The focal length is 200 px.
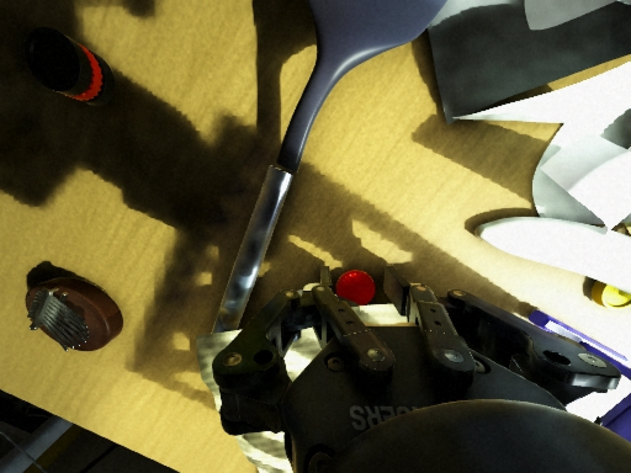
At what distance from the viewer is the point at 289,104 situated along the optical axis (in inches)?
5.45

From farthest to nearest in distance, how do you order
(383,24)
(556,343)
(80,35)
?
(80,35) > (383,24) > (556,343)

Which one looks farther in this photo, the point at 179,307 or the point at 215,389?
the point at 179,307

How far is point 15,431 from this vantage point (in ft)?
2.704

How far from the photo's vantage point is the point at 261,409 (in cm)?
6.5

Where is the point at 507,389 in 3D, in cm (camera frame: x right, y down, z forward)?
(6.0, 4.8, 6.3)

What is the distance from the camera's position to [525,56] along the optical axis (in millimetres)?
120

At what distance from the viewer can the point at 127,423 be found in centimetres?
21.5

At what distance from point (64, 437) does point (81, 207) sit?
4.054 ft

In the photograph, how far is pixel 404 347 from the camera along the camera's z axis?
0.079m

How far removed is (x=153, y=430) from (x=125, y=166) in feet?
0.895

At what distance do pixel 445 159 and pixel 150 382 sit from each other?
33.3cm

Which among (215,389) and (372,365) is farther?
(215,389)

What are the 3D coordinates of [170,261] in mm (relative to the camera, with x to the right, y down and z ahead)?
(-122, 21, 169)

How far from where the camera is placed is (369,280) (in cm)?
16.3

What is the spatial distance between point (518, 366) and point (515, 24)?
0.612 ft

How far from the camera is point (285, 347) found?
0.104 metres
